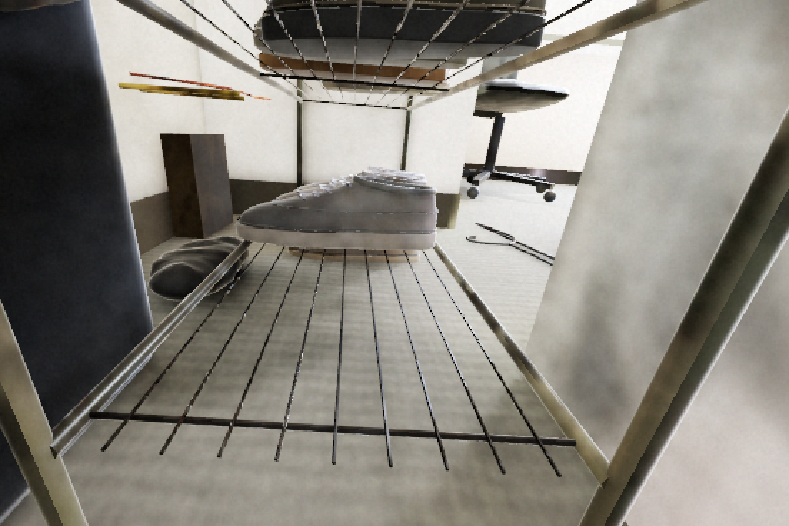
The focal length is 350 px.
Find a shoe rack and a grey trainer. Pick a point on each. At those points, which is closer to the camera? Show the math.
Shoe rack: at (769, 213), depth ~ 11.6 cm
Grey trainer: at (386, 222), depth ~ 46.1 cm
Comparison: 11.6 < 46.1
Closer to the camera: shoe rack
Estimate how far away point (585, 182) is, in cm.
31.0
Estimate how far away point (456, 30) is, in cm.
32.1
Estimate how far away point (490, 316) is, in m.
0.327
